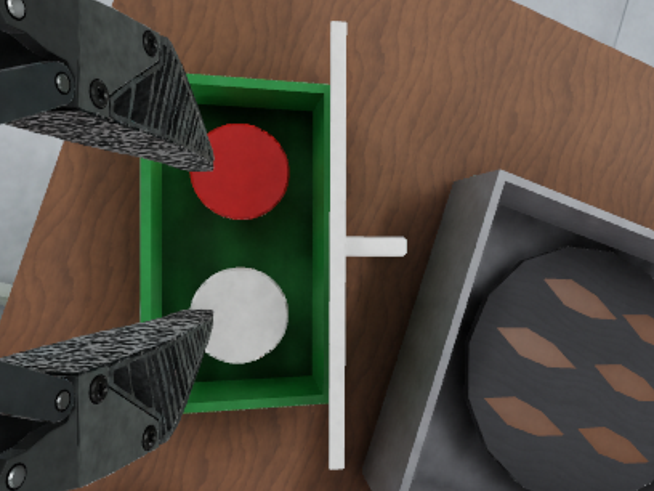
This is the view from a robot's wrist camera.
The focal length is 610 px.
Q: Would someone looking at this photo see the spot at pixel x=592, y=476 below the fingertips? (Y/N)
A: Y.
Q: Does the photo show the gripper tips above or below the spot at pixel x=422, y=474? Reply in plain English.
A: In the photo, the gripper tips are above the spot at pixel x=422, y=474.
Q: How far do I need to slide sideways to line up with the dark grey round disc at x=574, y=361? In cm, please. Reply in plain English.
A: I need to move sideways to line up with the dark grey round disc at x=574, y=361, and the move is 13.8cm right.
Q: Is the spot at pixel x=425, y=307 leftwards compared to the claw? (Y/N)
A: N
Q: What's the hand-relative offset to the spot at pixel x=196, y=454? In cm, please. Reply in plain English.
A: Measured from the fingertips in the gripper frame, the spot at pixel x=196, y=454 lies 4.3cm left, 10.1cm down and 7.7cm forward.
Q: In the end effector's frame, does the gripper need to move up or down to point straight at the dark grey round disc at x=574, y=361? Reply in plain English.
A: In the gripper's own frame, the vertical direction toward the dark grey round disc at x=574, y=361 is down.
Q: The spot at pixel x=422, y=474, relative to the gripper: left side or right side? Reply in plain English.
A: The spot at pixel x=422, y=474 is positioned to the gripper's right.
